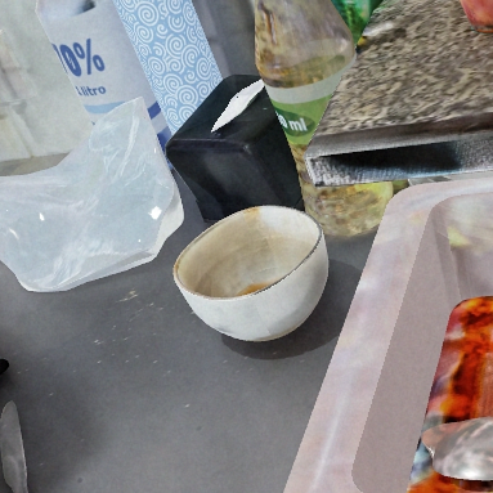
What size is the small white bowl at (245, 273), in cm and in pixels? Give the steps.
True size ≈ 11.4 cm
Edge pixels: (197, 315), (322, 231)
Apparent size = √((322 − 197)² + (315 − 231)²) = 151 px
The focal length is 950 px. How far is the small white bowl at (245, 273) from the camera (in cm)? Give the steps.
Depth = focal length × true size / apparent size = 950 × 11.4 / 151 = 71.7 cm
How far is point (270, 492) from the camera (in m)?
0.619
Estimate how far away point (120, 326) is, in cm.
82.0
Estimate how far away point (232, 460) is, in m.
0.653
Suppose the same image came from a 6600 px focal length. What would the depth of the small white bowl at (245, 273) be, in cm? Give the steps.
Depth = focal length × true size / apparent size = 6600 × 11.4 / 151 = 498.3 cm
